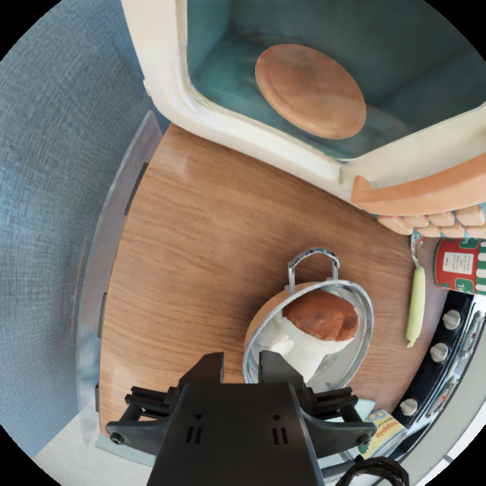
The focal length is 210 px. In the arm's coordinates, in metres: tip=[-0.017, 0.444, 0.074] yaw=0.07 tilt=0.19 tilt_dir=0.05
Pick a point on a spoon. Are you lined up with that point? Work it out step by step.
Spoon: at (411, 329)
Going straight down, the gripper lands at: (234, 342)
Error right in the picture: about 0.191 m
Error up in the picture: about -0.024 m (measured parallel to the ground, though from here the point appears above the landing spot)
Picture right, in the arm's axes = (cos(yaw), sin(yaw)) = (cos(0.07), sin(0.07)) = (0.998, 0.070)
Picture up, in the arm's axes = (-sin(yaw), cos(yaw)) = (-0.070, 0.998)
Move = error right * picture right + error up * picture up = 0.191 * (0.998, 0.070) + (-0.024) * (-0.070, 0.998) = (0.192, -0.011) m
New position = tip + move = (-0.017, 0.444) + (0.192, -0.011) = (0.175, 0.433) m
Length of the move = sqrt(0.192^2 + (-0.011)^2) = 0.192 m
Lined up (within 0.02 m)? 0.192 >= 0.02, so no
